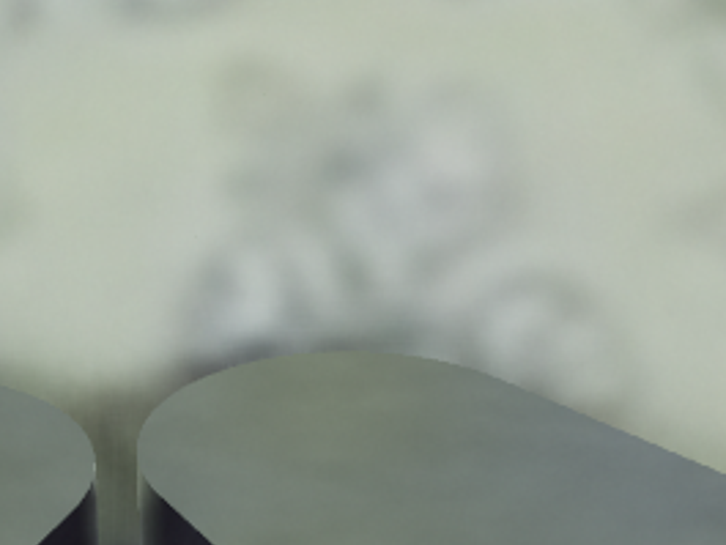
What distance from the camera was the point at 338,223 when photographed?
0.487 ft

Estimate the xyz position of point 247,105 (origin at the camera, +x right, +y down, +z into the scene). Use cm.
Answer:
(-0.7, -1.0, 14.8)

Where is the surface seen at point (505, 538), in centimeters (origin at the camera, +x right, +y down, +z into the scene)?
(0.6, 1.2, 11.1)

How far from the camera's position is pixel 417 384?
125mm

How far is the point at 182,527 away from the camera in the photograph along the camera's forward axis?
11.2 centimetres

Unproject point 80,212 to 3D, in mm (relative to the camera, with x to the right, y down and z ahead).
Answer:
(-17, -4, 146)

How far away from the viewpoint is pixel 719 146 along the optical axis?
0.496 ft

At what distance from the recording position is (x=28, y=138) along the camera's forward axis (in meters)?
0.146

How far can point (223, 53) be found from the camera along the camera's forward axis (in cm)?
14.8

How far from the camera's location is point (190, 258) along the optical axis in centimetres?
14.7

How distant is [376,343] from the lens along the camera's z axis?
0.149 metres

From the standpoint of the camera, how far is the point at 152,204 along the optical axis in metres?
0.147
